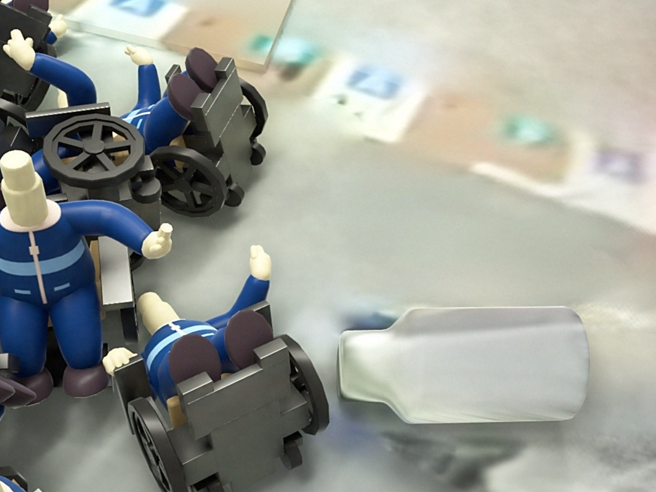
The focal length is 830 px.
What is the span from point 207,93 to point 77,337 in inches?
3.37

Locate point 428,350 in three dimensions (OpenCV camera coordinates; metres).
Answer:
(0.024, 0.026, 0.201)

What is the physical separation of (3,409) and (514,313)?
12.4 cm

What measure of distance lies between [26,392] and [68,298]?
0.025 m

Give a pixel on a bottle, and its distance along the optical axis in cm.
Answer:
[454,375], 20.0 cm

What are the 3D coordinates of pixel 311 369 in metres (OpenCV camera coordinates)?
(-0.004, 0.029, 0.190)

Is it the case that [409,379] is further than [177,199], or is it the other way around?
[177,199]

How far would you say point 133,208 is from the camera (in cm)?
22.2

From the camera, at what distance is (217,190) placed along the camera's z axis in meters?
0.239

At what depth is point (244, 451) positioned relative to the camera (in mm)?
187

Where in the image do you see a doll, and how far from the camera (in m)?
(44,278), 0.191 m

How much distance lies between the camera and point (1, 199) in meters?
0.213

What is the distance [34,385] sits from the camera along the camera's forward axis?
0.194 metres

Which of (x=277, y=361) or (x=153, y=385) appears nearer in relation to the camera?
(x=277, y=361)

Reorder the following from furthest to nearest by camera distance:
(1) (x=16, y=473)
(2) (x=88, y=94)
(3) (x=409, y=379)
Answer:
(2) (x=88, y=94), (3) (x=409, y=379), (1) (x=16, y=473)

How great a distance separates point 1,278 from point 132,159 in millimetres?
44

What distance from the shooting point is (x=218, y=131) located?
23.9 cm

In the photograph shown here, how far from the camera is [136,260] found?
23.7 cm

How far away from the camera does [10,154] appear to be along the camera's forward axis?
175mm
